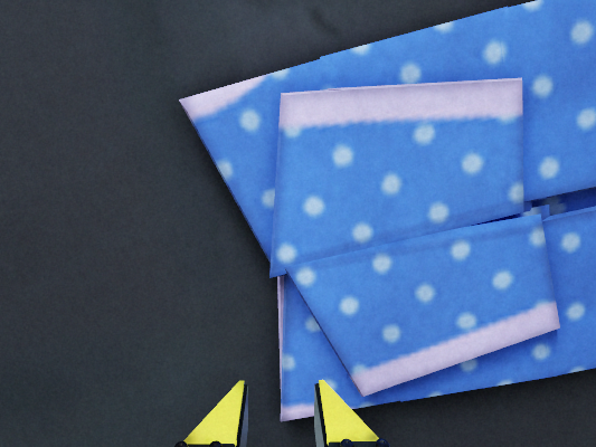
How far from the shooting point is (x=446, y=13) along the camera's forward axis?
0.163m

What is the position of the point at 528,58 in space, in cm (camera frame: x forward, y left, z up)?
(15.9, -9.8, 7.0)

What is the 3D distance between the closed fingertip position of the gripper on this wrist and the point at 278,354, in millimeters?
46

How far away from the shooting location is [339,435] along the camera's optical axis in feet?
0.377

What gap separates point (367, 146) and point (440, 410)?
151 mm

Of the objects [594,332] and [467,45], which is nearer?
[467,45]

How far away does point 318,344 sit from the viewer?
0.600 ft

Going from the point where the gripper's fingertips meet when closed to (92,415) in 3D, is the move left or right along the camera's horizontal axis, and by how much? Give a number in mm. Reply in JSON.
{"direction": "left", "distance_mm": 107}

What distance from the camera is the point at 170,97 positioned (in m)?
0.166

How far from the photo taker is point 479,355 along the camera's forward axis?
0.182 m

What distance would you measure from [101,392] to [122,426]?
23mm

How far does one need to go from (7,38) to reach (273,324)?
183mm

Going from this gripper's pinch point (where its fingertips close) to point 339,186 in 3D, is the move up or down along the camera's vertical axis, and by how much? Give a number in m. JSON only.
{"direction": "up", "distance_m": 0.089}

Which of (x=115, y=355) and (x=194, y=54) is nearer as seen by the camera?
(x=194, y=54)

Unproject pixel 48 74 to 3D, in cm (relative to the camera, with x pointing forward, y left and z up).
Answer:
(16.2, 11.4, 6.8)

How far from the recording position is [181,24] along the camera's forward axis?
16.0cm

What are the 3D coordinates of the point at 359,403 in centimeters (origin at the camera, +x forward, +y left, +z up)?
(19.2, -3.2, -9.4)

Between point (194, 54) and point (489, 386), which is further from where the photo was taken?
point (489, 386)

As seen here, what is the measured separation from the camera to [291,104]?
0.156 m

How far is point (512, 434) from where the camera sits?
208 mm

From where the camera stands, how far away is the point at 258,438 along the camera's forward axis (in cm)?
20.4

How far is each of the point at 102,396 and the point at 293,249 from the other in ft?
0.447

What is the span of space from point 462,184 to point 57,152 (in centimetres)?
18.8

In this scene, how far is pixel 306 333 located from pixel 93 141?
139 mm

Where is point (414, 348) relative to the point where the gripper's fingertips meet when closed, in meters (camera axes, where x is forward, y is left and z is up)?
(0.032, -0.063, 0.012)
